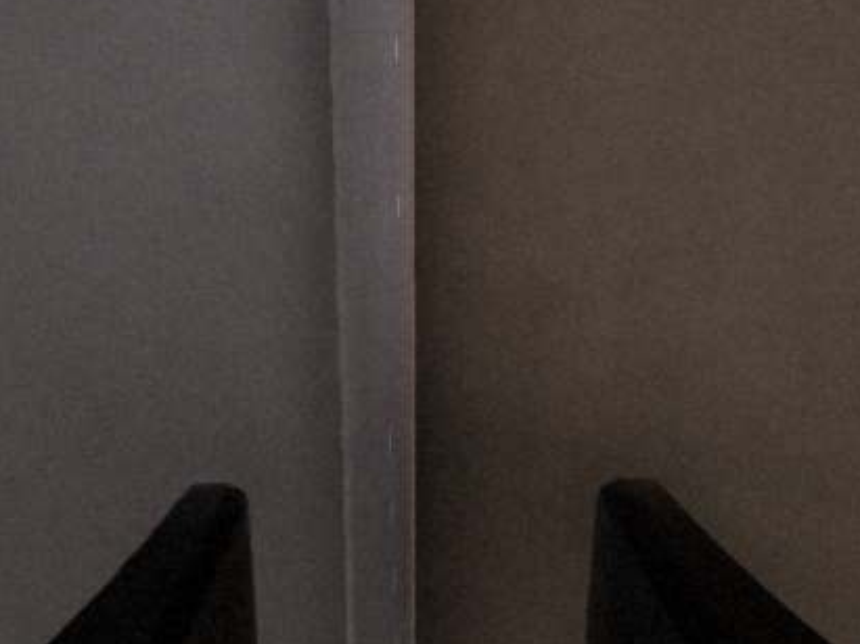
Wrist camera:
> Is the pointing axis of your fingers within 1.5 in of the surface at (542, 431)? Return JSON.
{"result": true}
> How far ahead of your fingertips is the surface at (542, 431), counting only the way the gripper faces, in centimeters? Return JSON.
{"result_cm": 2.5}
